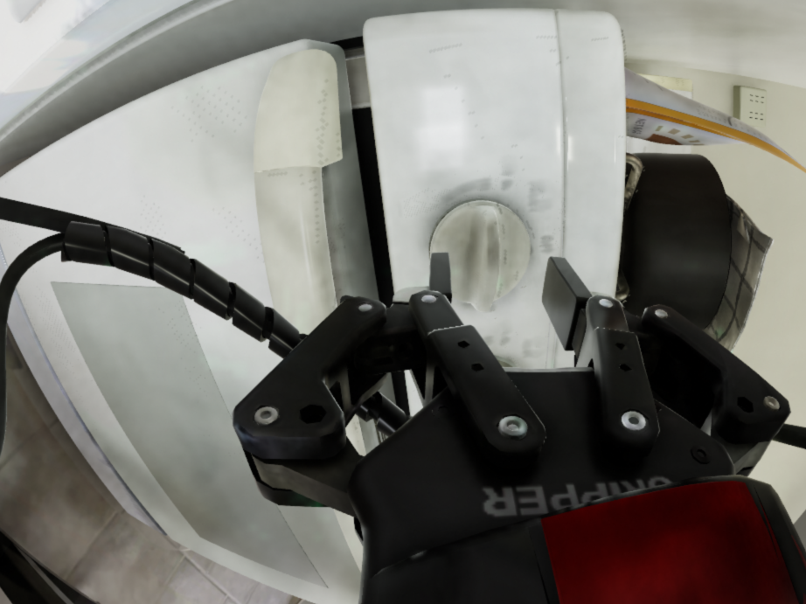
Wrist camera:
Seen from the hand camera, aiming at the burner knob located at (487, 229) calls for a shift up.
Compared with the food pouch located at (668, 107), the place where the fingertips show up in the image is lower.
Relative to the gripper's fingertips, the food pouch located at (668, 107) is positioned 5in to the right, 3in up and 4in forward.
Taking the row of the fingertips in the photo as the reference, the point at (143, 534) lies below it.
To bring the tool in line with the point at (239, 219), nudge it left.
